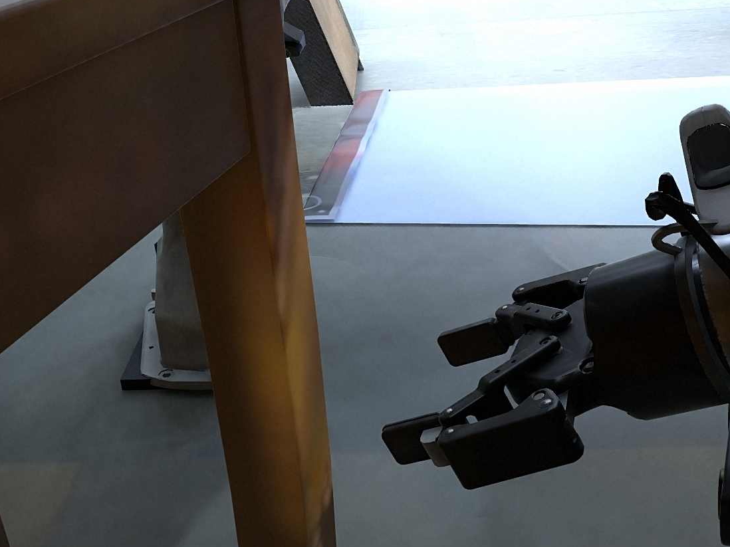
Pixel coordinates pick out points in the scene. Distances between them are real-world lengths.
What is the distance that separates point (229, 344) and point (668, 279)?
0.660 ft

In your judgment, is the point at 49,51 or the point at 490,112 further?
the point at 490,112

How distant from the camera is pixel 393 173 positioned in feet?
4.468

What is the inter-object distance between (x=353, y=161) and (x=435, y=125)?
21.8cm

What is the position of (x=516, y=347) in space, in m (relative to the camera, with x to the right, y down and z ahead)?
(0.077, 0.038, 0.457)

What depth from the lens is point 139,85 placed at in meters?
0.290

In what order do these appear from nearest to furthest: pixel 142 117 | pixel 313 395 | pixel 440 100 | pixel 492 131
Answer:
pixel 142 117 → pixel 313 395 → pixel 492 131 → pixel 440 100

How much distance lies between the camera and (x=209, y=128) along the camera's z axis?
0.338 metres

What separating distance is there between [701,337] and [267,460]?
0.217 m

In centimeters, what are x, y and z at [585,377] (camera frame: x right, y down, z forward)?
(9.8, 4.7, 40.1)

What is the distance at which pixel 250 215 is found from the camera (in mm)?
391

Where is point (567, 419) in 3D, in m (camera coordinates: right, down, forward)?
(0.087, 0.063, 0.384)

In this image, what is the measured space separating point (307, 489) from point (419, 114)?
4.017 ft

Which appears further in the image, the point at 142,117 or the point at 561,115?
the point at 561,115

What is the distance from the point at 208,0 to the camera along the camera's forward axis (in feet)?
1.047

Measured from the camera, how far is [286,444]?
445 mm

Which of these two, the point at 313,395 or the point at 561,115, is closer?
the point at 313,395

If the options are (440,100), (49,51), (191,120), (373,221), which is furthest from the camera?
(440,100)

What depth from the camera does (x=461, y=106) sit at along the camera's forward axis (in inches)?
64.75

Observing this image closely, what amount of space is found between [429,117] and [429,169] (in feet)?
0.835

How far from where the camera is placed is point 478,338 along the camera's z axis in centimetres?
51.1

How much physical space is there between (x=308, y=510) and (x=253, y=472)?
36 millimetres

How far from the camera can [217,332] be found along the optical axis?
426mm
